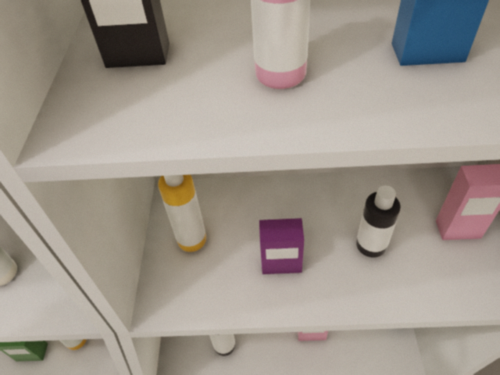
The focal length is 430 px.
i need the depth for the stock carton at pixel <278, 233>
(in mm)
Approximately 632 millimeters.
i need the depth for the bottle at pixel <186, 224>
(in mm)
Approximately 666 millimeters.
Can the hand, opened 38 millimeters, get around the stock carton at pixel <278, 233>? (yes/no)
No.
